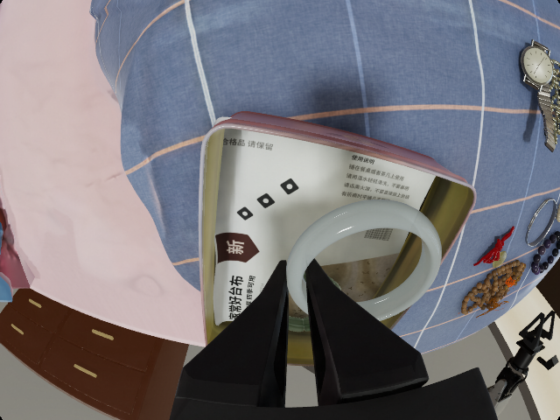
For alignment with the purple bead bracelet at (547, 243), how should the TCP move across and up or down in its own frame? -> 13.9 in to the right; 1.8 in down
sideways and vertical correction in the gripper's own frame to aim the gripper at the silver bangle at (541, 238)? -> 13.1 in to the right; 1.5 in down
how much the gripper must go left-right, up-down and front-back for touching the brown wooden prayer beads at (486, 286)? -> 9.7 in to the right; 4.1 in down; 2.0 in forward
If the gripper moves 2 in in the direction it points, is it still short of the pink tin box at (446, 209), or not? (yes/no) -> No
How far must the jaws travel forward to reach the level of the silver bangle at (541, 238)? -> 2.2 in
